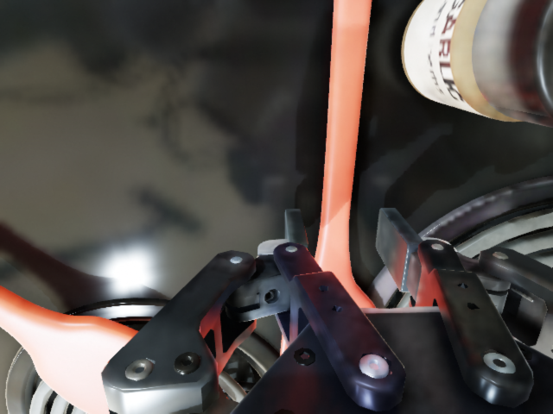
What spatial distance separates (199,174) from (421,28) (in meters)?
0.11

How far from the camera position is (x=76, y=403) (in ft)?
0.64

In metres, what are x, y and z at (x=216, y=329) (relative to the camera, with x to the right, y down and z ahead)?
(-0.017, 0.034, 0.101)

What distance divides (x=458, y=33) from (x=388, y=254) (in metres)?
0.09

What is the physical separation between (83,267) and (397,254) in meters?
0.15

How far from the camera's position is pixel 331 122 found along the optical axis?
0.485ft

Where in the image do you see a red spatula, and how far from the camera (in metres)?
(341, 90), 0.142 metres

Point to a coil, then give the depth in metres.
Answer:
[511, 226], 0.167 metres

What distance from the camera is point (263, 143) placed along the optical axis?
0.16 metres

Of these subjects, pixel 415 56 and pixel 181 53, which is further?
pixel 181 53

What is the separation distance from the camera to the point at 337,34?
0.14 metres

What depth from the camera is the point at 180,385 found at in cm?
7.2

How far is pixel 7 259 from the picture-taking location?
0.18 metres

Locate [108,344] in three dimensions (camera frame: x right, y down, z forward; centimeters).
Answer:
(-8.3, 6.8, 17.9)

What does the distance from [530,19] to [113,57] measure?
143 mm

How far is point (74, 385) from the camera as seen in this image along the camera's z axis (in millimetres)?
189

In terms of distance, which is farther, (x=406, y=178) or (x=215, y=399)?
(x=406, y=178)

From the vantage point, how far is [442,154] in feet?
0.54

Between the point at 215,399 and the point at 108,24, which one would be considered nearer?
the point at 215,399
